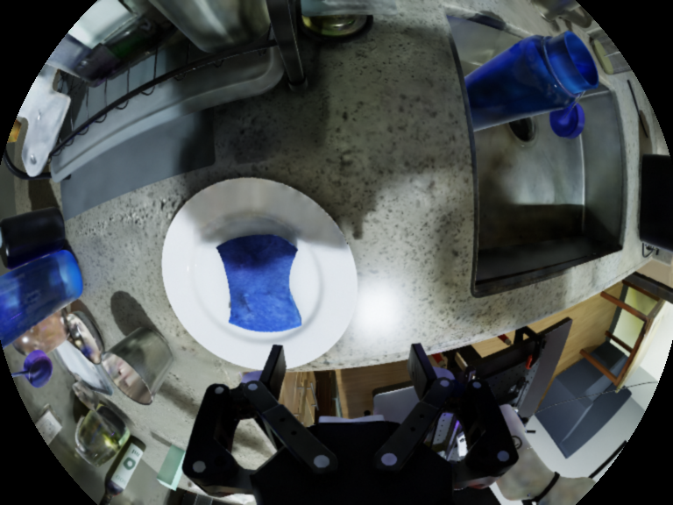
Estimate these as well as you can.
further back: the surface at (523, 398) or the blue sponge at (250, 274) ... The surface at (523, 398)
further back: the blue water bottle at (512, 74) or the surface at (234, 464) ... The blue water bottle at (512, 74)
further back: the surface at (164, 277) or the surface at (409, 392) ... The surface at (409, 392)
